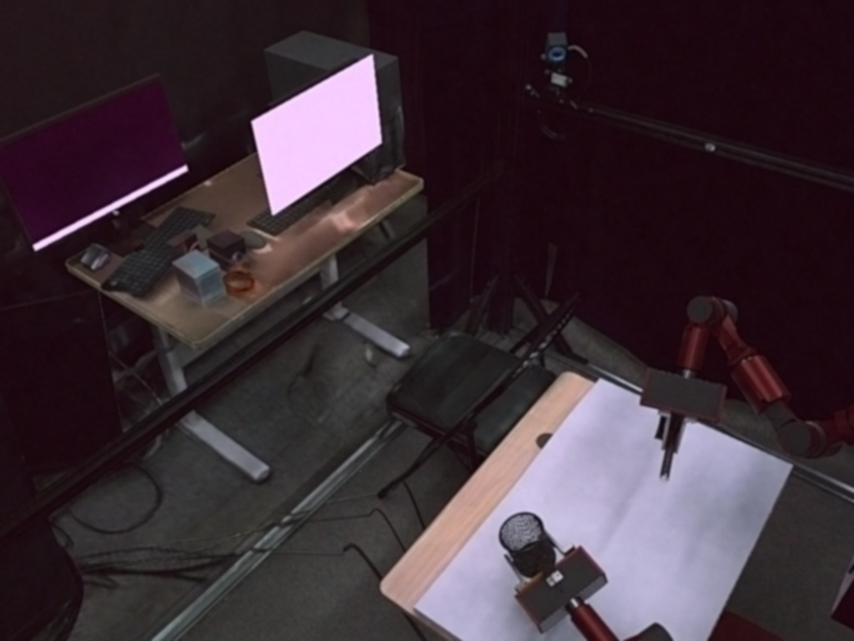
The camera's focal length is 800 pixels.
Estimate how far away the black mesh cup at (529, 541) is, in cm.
162.0
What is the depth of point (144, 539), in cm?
248.9
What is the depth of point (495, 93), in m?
2.604
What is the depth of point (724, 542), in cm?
171.0
